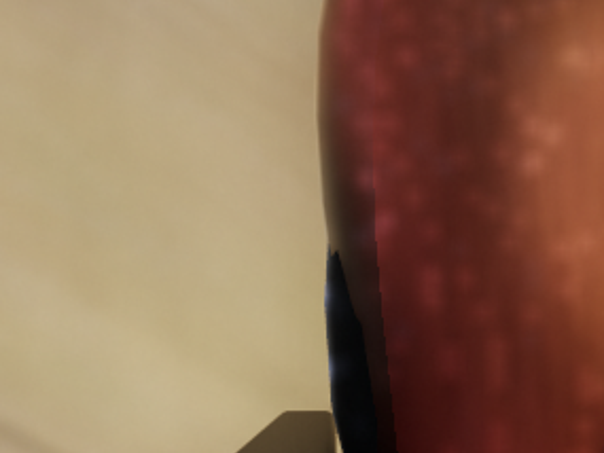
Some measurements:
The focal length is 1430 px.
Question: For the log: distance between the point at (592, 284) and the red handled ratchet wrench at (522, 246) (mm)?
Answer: 6

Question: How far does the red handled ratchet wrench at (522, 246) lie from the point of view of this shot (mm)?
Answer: 83

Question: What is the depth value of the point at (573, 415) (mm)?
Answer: 90

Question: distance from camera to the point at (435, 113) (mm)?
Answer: 81

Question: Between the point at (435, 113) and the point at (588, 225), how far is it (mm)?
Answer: 11

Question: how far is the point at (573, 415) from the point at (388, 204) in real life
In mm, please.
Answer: 18

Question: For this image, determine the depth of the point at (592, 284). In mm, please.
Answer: 85

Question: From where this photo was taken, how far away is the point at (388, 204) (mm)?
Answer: 85

